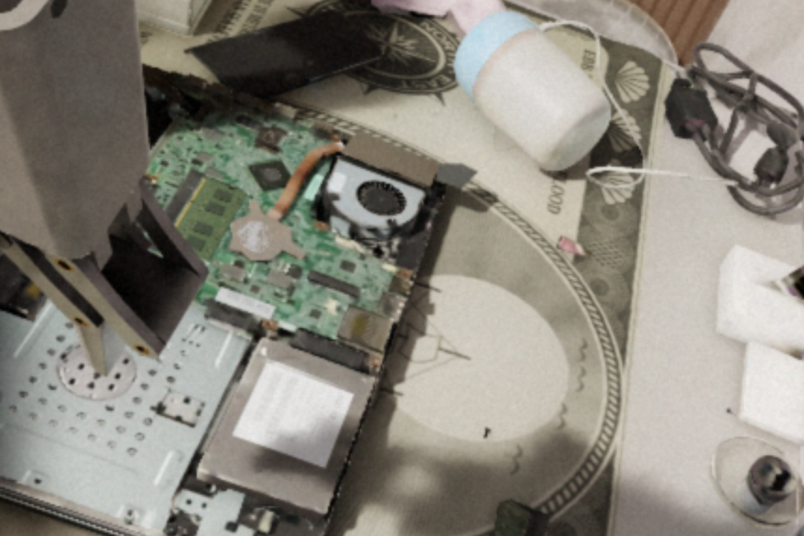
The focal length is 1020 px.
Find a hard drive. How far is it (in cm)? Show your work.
Location: (295, 416)
Edge pixels: (228, 406), (348, 451)
Size in pixels = sqrt((348 - 228)**2 + (451 - 406)**2) = 128 px
Physical size ~ 7.0 cm
Depth = focal length * physical size / size in pixels = 1020 * 7.0 / 128 = 55.8 cm
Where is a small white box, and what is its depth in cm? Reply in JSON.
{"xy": [754, 285], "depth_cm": 75.8}
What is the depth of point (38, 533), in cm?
50.7
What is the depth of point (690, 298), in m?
0.767
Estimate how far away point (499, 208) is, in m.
0.764
